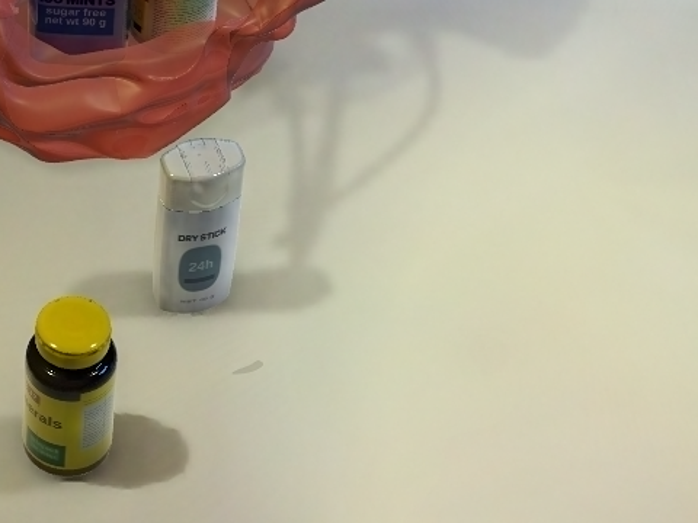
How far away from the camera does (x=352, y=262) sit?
2.068m

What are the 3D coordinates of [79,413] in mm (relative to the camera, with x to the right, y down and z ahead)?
(-146, 82, 1900)

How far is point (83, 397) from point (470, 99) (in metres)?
0.388

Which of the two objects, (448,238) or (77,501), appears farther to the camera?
(448,238)

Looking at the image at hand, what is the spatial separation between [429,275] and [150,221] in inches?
6.61

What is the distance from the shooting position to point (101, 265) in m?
2.048

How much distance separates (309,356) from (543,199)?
192 millimetres

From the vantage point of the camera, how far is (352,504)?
1.954 meters

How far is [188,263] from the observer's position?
78.50 inches

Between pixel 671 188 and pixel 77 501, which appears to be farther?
pixel 671 188

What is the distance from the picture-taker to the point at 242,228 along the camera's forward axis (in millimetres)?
2076

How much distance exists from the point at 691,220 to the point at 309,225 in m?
0.232

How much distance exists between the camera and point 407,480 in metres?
1.969

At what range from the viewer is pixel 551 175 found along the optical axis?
212.7cm

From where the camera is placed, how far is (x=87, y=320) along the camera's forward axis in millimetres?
1880

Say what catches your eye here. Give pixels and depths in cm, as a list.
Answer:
- white bottle [182,256]: 198.9 cm

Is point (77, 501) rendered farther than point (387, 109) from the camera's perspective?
No

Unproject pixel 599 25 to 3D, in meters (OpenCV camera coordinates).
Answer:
(0.158, -0.149, 2.213)
